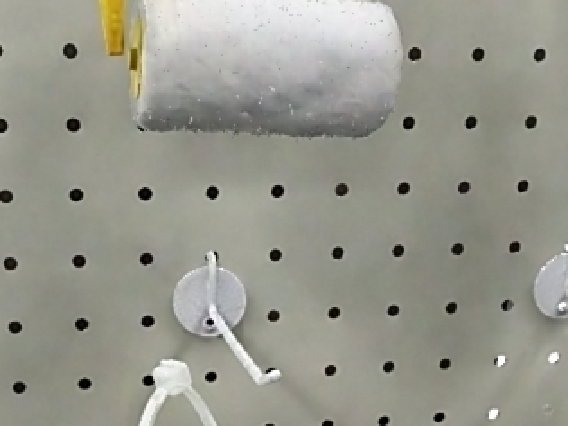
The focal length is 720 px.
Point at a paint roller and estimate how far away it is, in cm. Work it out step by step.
Position in the image: (266, 67)
Edges: (127, 56), (400, 68)
Size in pixels = √((400 - 127)² + (68 - 56)²) = 273 px
True size ≈ 8.2 cm
Distance from the camera = focal length · true size / size in pixels = 720 · 8.2 / 273 = 21.6 cm
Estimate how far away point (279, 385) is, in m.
0.342
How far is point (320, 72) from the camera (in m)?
0.211
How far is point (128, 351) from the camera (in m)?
0.326
